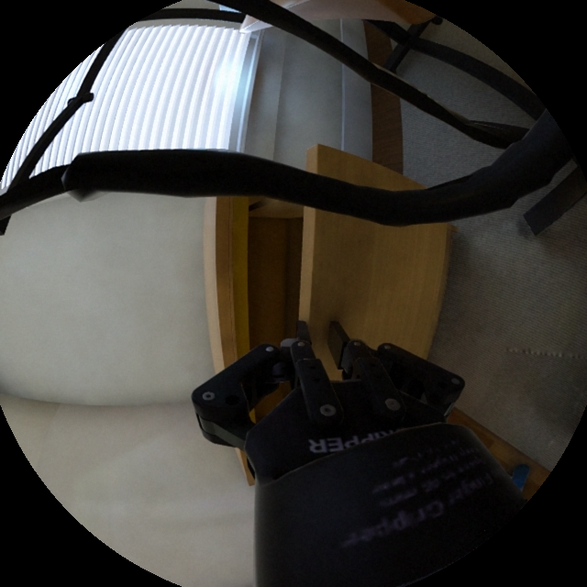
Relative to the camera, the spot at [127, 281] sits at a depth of 0.66 m.
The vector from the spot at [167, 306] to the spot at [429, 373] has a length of 0.88 m.
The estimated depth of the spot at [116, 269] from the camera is 0.62 m.
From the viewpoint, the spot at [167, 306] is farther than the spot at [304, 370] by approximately 0.67 m.
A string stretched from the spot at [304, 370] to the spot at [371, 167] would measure 0.16 m.
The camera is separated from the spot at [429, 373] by 0.09 m.
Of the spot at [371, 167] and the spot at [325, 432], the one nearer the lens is the spot at [325, 432].
